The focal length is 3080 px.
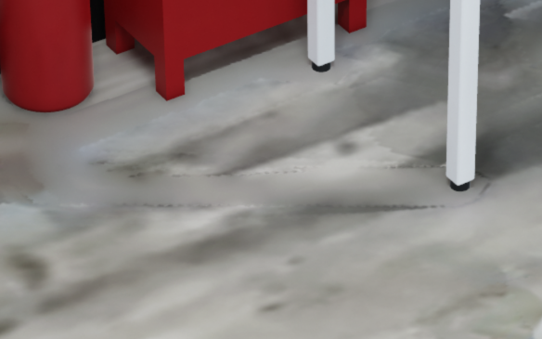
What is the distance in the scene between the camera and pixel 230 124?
4299 millimetres

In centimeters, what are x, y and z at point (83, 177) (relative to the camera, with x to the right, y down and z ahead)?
(-25.6, 1.1, 420.3)

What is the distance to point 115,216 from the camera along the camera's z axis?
162.64 inches

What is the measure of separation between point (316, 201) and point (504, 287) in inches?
12.16

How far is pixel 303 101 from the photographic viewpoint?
4.342 m

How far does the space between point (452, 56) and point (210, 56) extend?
0.510 metres

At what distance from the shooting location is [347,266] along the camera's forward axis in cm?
403.8

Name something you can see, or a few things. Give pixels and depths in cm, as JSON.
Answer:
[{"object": "red fire extinguisher", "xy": [43, 79], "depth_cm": 429.0}]

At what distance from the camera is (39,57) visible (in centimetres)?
426.8

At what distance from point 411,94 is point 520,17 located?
255mm

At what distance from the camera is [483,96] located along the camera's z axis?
434.7 centimetres

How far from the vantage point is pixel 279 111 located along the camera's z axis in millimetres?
4323

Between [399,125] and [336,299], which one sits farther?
[399,125]

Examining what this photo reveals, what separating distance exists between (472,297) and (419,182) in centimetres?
25.8

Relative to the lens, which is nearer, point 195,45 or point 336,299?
point 336,299

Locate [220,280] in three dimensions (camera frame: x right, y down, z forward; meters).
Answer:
(-0.066, 0.145, 4.016)

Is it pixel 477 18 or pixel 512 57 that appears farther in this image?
pixel 512 57

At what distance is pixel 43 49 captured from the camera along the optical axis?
426.1 centimetres
